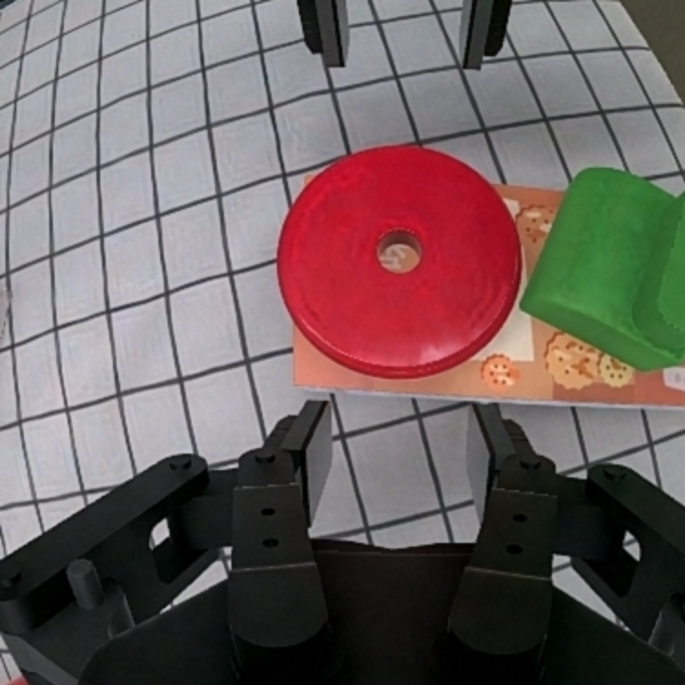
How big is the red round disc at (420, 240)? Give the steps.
Real span ≈ 9.6 cm
Edges: (315, 346), (484, 177)
Apparent span = √((484 − 315)² + (346 − 177)²) = 239 px
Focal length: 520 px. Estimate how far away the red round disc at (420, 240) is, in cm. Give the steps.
Depth = focal length × real span / apparent span = 520 × 9.6 / 239 = 20.9 cm
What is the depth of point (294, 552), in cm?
7.1
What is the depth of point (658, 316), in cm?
15.5
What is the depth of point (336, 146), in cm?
26.9
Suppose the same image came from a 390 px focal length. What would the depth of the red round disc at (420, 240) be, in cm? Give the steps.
Depth = focal length × real span / apparent span = 390 × 9.6 / 239 = 15.7 cm
